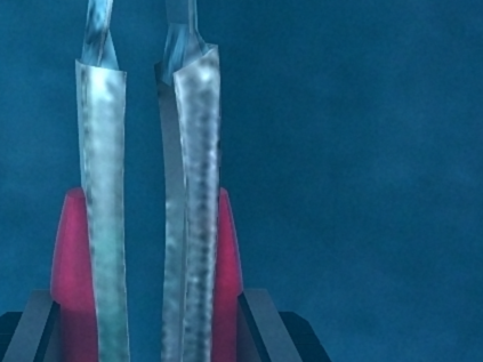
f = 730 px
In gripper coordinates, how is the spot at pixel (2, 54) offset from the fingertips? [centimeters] 4cm left; 6cm up; 6cm forward
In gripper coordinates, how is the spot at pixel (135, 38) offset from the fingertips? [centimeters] 0cm left; 6cm up; 6cm forward
